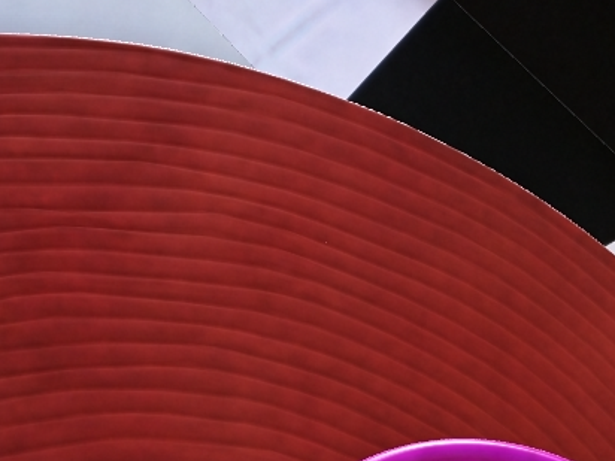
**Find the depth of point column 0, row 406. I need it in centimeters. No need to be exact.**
Approximately 23cm

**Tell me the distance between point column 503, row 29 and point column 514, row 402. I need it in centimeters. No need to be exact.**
Approximately 16cm

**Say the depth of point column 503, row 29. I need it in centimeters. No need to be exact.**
Approximately 39cm

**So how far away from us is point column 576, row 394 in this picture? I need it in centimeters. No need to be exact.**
Approximately 28cm

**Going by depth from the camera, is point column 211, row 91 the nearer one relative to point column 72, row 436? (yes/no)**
No

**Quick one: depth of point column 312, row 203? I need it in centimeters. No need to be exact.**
Approximately 27cm

